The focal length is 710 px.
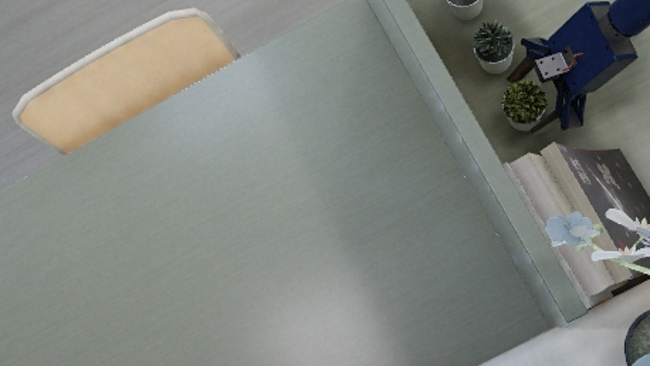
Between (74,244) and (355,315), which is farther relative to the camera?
(74,244)

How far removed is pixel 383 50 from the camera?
1.09 m

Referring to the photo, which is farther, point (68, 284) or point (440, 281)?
point (68, 284)

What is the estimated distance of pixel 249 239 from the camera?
1084mm

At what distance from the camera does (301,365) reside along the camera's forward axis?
3.342 feet

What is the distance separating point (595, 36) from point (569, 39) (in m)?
0.04

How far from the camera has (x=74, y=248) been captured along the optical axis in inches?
45.85

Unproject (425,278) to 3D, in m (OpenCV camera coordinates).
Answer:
(0.142, 0.135, 0.996)

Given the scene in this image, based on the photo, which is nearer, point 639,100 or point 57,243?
point 639,100

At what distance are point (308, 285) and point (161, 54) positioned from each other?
447 millimetres

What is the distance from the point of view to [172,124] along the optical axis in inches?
45.91

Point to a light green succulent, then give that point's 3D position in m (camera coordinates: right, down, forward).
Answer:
[521,98], at (0.262, -0.112, 0.928)

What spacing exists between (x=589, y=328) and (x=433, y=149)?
0.38m

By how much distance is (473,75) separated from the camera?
1.04 meters

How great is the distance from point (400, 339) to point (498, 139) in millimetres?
317

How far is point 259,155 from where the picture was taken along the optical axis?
111.1cm

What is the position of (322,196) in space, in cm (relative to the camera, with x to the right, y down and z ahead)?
(-0.2, 2.0, 106.6)

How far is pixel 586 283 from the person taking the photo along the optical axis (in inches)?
28.05
